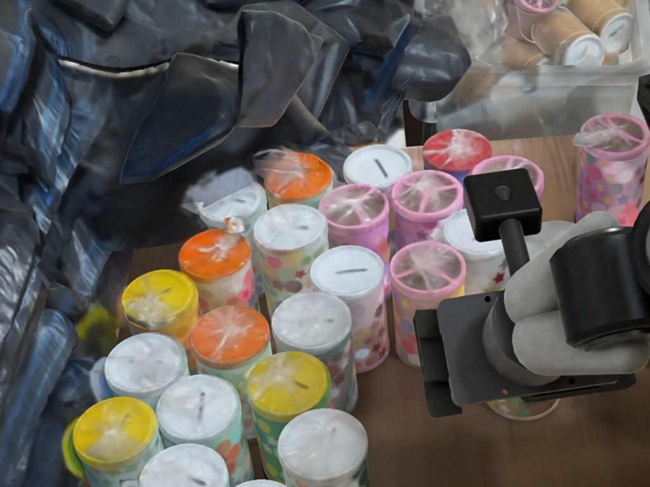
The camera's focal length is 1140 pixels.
How far does the point at (326, 181) lie from the point of view of this shot? (Unit: inches) -> 39.5 inches
What's the distance to the point at (537, 118) from the camera position? (Unit: inches) -> 62.4 inches
the depth at the point at (598, 206)? (Unit: inches) -> 40.7 inches
For this image, is the camera closer to the point at (247, 402) or not, when compared with the point at (221, 58)? -> Yes
What's the distance to the point at (218, 480) from the camera position? (Unit: inches) -> 30.7 inches
